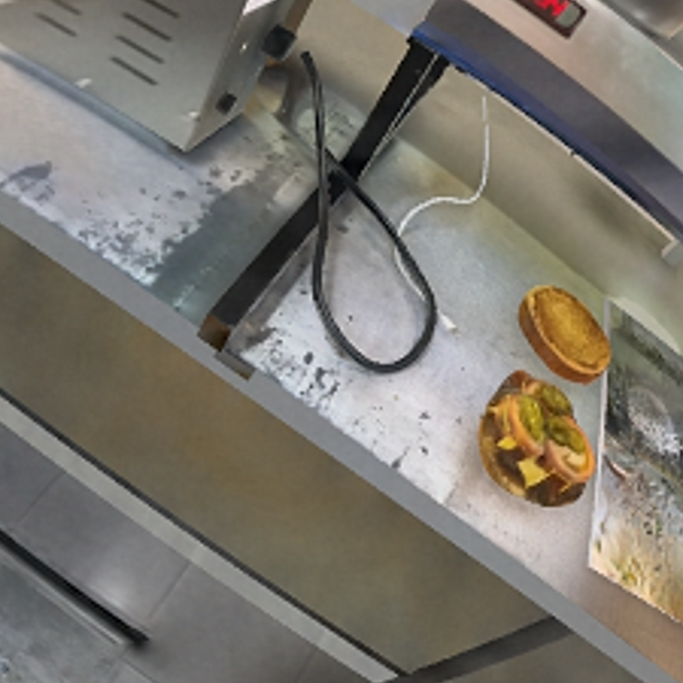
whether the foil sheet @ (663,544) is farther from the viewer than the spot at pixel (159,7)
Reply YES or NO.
YES

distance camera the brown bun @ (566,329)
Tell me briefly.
78 cm or so.

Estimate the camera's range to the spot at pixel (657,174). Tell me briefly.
I'd say 58 cm.

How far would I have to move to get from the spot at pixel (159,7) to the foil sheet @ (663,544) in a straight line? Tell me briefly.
Looks like 72 cm.

